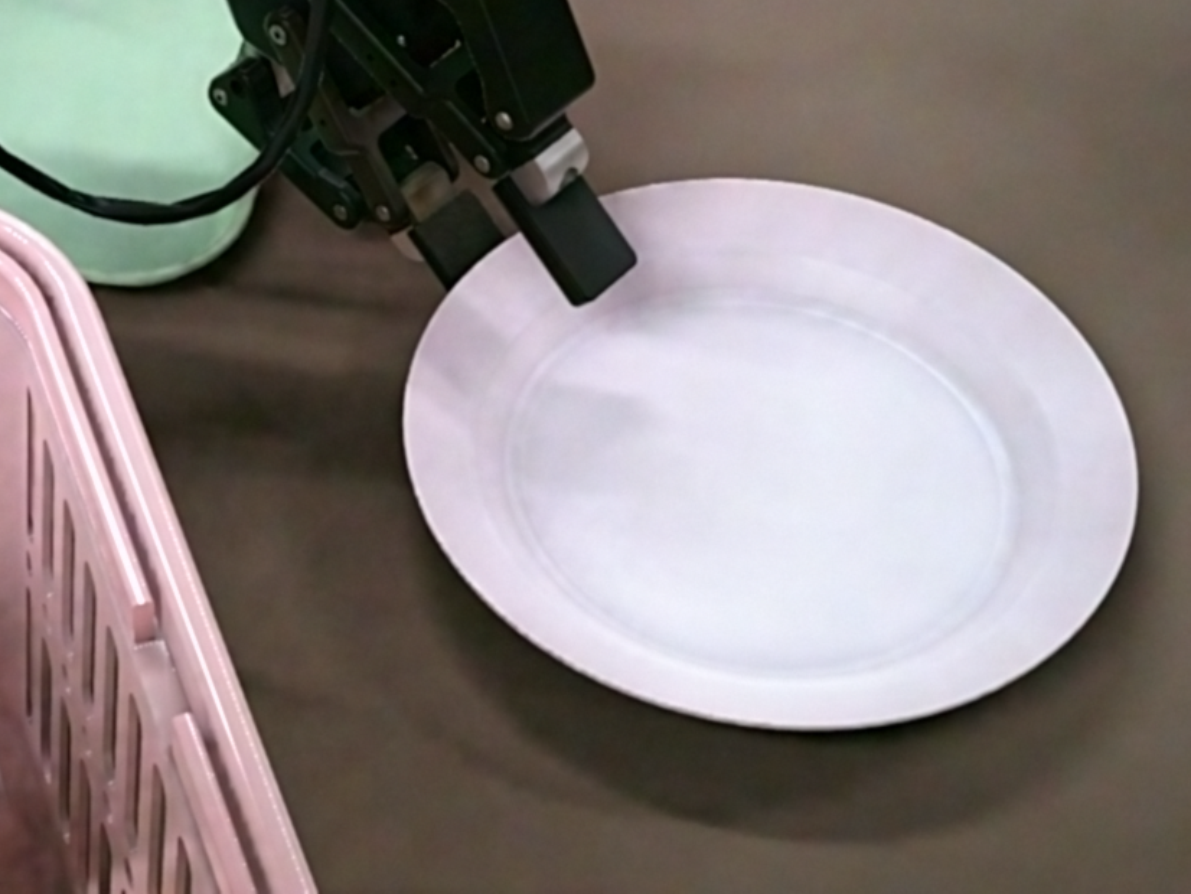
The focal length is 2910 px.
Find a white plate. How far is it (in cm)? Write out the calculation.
Pixel: (819, 462)
Edges: (405, 393), (1134, 515)
Size in pixels = √((1134 − 405)² + (515 − 393)²) = 739 px
Physical size ≈ 18.4 cm
Depth = focal length × physical size / size in pixels = 2910 × 18.4 / 739 = 72.5 cm
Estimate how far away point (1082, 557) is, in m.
0.71
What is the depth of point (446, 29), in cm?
74.7
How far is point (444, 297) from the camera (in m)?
0.80
